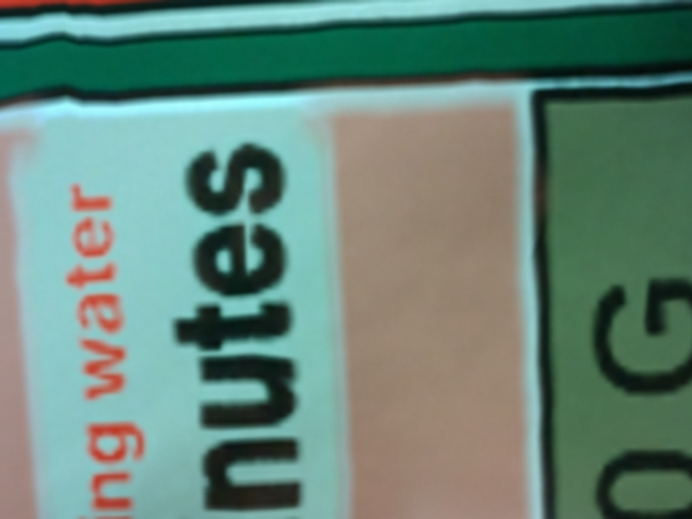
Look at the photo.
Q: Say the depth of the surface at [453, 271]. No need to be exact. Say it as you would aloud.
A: five centimetres
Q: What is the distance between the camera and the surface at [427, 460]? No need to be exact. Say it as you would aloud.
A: six centimetres
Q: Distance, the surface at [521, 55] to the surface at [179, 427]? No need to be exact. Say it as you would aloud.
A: three centimetres
